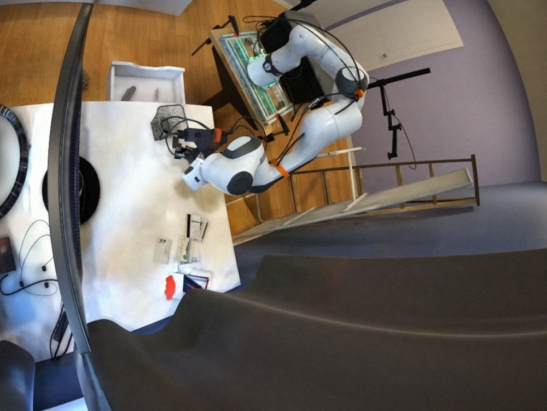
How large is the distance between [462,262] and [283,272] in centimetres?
56.1

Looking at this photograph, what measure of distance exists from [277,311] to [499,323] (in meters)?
0.485

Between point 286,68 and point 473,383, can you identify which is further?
point 286,68

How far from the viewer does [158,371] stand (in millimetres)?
338

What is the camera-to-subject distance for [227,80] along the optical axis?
1108 mm

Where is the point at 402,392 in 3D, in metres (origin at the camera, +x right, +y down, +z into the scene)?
(0.175, 0.253, 0.232)

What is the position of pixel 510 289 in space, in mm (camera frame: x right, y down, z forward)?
(556, 196, 357)

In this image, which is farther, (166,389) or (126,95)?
(126,95)

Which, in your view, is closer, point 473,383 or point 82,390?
point 473,383

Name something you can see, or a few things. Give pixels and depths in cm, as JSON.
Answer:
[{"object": "cream reading card", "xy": [184, 250], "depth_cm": 80.7}, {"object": "dark streaked ring", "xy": [1, 211], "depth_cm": 34.9}, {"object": "black computer monitor", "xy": [60, 216], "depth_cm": 23.5}, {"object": "dark red case", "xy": [2, 261], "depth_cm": 35.0}]

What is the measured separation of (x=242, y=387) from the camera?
355 mm

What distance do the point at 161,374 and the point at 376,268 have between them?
57.9 cm

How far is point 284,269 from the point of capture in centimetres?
81.4

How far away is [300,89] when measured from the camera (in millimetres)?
1250

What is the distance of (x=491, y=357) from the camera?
0.189m

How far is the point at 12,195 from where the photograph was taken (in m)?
0.379

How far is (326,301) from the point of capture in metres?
0.640

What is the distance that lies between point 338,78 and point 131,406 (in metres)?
0.874
